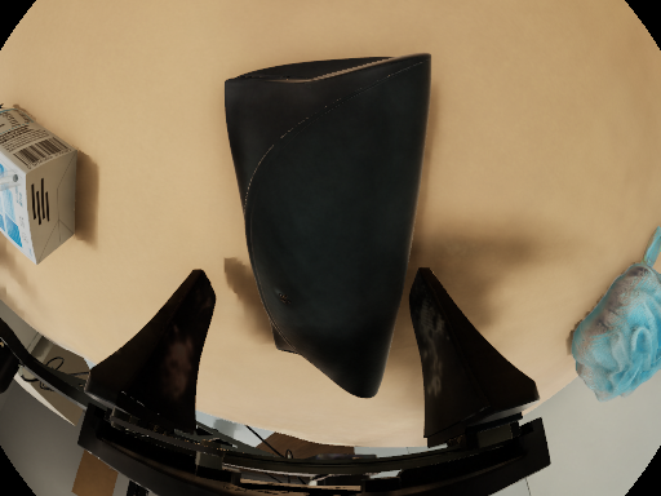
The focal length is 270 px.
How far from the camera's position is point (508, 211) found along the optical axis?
0.118m

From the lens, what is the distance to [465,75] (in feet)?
0.274

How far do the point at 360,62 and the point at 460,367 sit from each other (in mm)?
108

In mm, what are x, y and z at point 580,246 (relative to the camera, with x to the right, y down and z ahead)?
(181, -1, 131)

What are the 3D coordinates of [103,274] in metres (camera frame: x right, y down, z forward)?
(-0.160, 0.019, 0.139)

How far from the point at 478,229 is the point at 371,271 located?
0.075 metres

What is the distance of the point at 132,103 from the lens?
85 millimetres

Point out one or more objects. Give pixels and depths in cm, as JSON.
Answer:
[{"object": "black curved container", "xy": [333, 287], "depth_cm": 9.3}]

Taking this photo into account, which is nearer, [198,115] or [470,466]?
[470,466]

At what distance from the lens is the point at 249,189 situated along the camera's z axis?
8.6cm

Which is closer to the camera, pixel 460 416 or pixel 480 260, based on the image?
pixel 460 416

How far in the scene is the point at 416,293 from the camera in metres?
0.111

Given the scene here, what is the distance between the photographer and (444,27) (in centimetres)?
7.3

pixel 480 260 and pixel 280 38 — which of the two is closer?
pixel 280 38

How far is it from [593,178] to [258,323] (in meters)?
0.236

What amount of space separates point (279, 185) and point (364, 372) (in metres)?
0.100

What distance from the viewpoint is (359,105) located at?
0.059 metres

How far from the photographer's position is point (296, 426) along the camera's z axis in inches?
10.67
